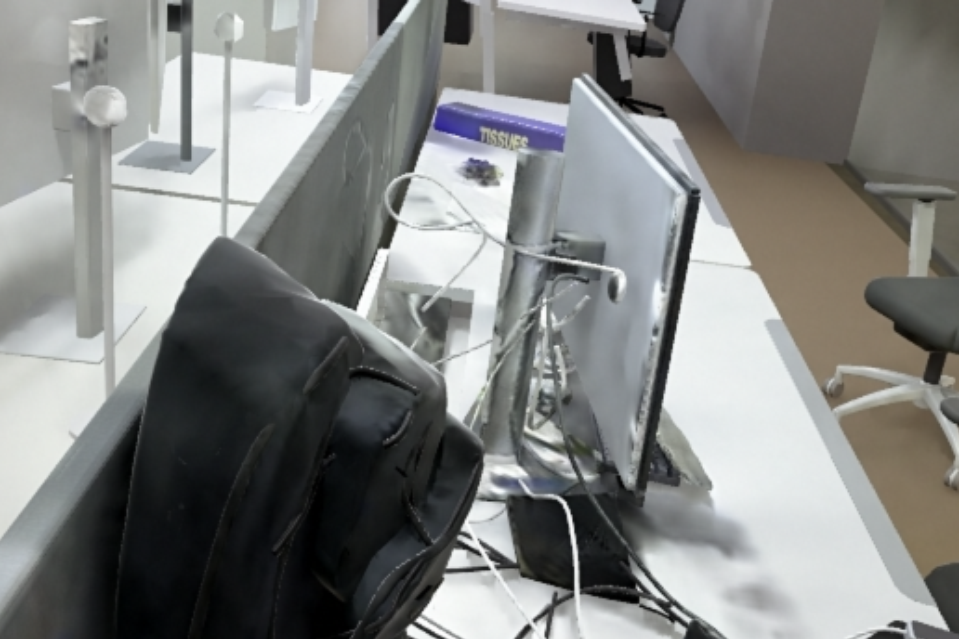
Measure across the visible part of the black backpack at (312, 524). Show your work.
Actual size ≈ 19.7 cm
Edge pixels: (126, 516), (459, 531)
Apparent size = √((459 - 126)² + (531 - 516)²) = 333 px
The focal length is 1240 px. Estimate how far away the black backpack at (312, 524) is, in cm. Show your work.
Distance from the camera = focal length × actual size / apparent size = 1240 × 19.7 / 333 = 73.4 cm
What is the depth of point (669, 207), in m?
1.330
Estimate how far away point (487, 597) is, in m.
1.357
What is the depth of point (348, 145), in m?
1.717
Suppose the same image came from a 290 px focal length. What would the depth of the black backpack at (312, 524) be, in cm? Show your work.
Distance from the camera = focal length × actual size / apparent size = 290 × 19.7 / 333 = 17.2 cm
